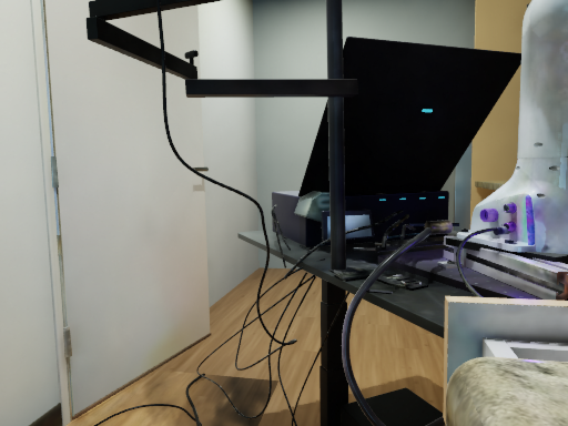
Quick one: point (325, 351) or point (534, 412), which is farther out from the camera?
point (325, 351)
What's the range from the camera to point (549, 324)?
347 mm
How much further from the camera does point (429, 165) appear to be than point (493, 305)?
721 mm
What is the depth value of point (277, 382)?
1848 mm
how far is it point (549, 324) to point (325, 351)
1038 mm
